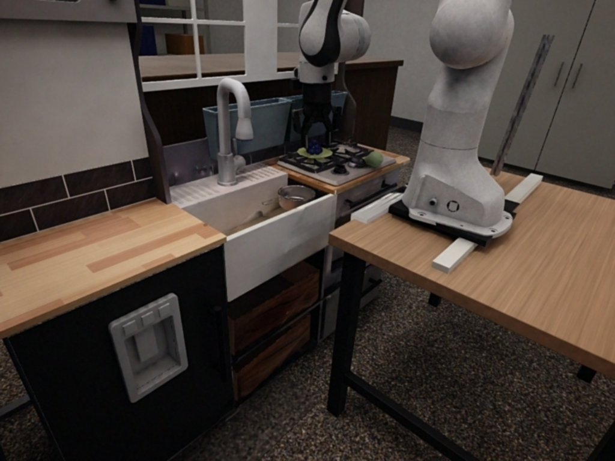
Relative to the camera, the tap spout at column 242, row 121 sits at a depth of 75.4 centimetres.
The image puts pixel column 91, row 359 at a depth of 58.8 centimetres.
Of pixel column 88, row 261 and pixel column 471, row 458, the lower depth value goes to pixel column 88, row 261.
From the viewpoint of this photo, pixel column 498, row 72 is 68.4 centimetres away.
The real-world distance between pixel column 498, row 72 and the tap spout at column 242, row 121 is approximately 48.8 centimetres.
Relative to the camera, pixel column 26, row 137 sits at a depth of 61.9 centimetres.
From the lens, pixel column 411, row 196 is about 77.4 centimetres away.
